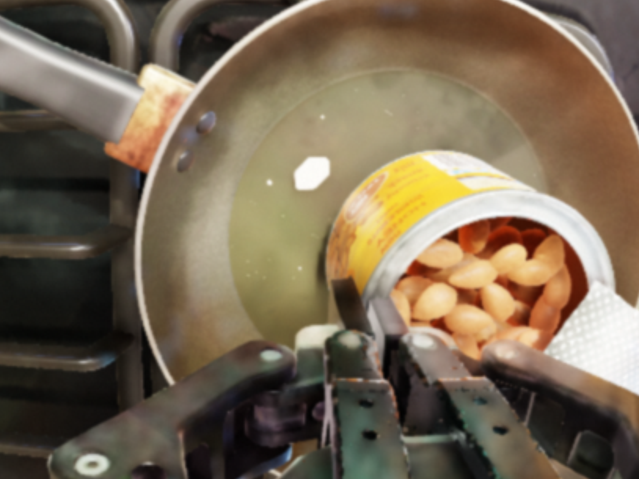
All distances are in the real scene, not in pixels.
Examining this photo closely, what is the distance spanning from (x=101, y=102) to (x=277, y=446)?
0.396 ft

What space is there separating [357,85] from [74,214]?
6.64 inches

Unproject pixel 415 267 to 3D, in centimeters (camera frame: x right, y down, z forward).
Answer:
(3.2, 0.9, 19.0)

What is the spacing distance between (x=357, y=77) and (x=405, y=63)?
0.020 m

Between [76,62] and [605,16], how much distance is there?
0.269 m

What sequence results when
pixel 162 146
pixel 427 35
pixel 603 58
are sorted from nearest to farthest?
pixel 162 146 < pixel 427 35 < pixel 603 58

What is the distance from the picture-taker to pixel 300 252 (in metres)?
0.233

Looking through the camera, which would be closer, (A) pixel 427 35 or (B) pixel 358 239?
(B) pixel 358 239

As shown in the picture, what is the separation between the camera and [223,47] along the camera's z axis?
27.3 cm

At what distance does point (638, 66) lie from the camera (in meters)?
0.287

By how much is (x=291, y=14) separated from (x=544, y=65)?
98 mm

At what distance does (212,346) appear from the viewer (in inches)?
8.84

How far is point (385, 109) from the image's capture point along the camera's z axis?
0.219 meters

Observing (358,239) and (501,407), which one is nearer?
(501,407)

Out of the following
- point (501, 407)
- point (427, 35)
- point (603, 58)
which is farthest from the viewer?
point (603, 58)

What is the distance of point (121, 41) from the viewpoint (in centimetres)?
22.7

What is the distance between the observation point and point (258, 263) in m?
0.232

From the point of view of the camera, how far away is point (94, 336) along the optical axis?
1.017 ft

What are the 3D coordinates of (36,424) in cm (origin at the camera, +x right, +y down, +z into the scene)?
(-18.1, 11.9, 32.3)

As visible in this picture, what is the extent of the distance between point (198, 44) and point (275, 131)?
0.089 metres

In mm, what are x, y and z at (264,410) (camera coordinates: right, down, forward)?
(-11, 37, 119)

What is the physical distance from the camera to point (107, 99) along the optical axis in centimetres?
17.3
